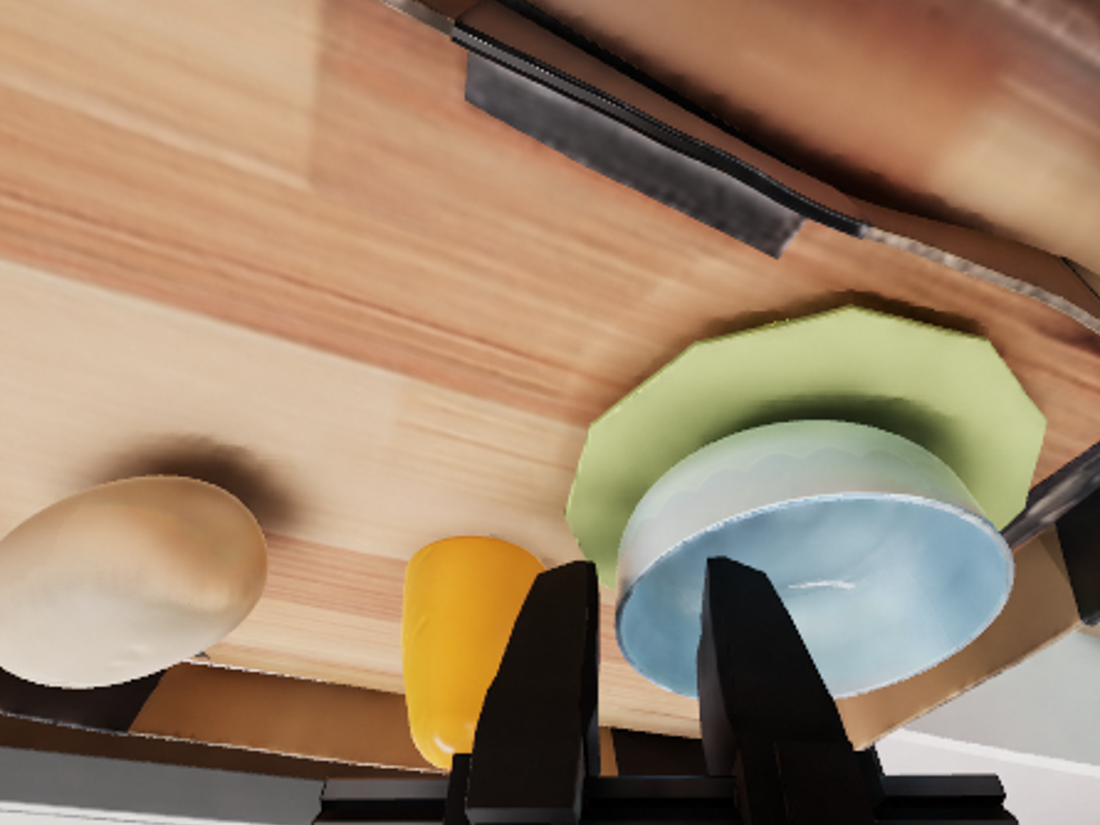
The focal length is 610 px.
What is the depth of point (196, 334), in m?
0.109
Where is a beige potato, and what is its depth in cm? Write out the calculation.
Pixel: (152, 564)
Opposite edges: (86, 489), (148, 674)
Size in the image = √((148 − 86)² + (674 − 489)²) = 195 px
True size ≈ 3.7 cm
Distance from the camera = focal length × true size ÷ size in the image = 610 × 3.7 ÷ 195 = 11.6 cm
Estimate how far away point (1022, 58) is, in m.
0.081
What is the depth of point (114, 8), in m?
0.077
